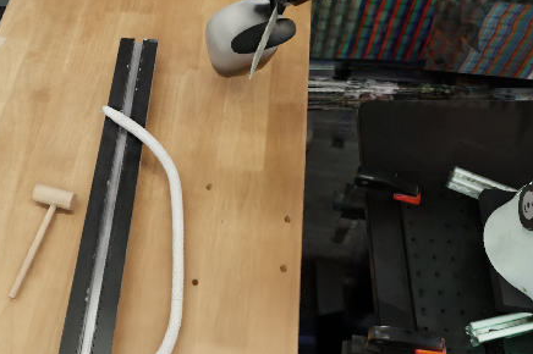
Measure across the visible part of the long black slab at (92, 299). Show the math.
Physical size ≈ 6.9 cm
Endpoints: (69, 295), (119, 305)
Size in pixels = √((119 - 69)² + (305 - 295)²) = 51 px
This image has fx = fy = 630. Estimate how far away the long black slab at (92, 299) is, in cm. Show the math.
Depth = focal length · physical size / size in pixels = 630 · 6.9 / 51 = 85.2 cm
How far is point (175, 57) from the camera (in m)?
1.165
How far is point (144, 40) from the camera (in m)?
1.112
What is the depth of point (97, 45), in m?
1.186
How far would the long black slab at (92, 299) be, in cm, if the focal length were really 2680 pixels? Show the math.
Depth = focal length · physical size / size in pixels = 2680 · 6.9 / 51 = 362.6 cm
